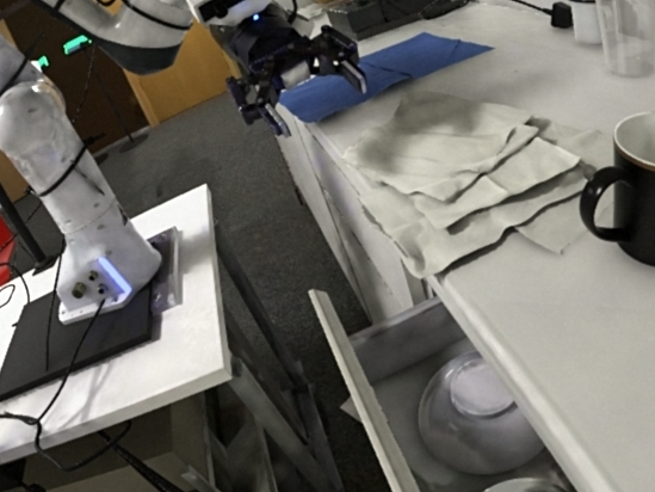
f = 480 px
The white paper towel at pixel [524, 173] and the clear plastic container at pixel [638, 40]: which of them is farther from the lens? clear plastic container
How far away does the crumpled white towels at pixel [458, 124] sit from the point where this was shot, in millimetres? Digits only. 545
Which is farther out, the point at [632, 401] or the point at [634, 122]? point at [634, 122]
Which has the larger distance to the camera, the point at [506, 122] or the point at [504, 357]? point at [506, 122]
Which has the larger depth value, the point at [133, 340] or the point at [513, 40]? point at [513, 40]
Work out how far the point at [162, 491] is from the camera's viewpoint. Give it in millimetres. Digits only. 699
